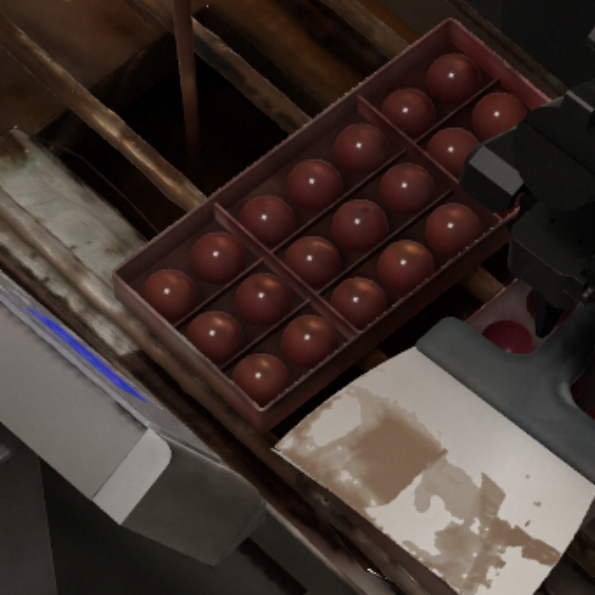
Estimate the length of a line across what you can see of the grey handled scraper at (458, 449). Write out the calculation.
True size ≈ 15.0 cm
Opposite edges: (388, 538), (548, 337)
Size in the image = √((548 - 388)² + (538 - 337)²) = 257 px
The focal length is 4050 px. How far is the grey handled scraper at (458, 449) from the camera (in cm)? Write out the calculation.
Depth = focal length × true size / size in the image = 4050 × 15.0 / 257 = 236.4 cm
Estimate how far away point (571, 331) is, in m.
2.30
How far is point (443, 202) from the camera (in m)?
2.43
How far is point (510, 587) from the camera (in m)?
2.23
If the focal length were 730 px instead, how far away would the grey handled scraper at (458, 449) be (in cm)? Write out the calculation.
Depth = focal length × true size / size in the image = 730 × 15.0 / 257 = 42.6 cm
